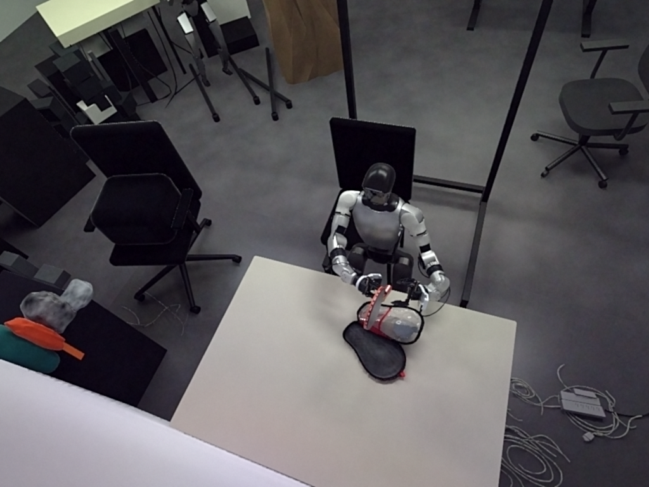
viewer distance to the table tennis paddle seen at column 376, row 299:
1.3 m
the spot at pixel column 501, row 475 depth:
2.0 m
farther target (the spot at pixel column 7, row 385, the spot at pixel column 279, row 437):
The spot at pixel column 279, row 437
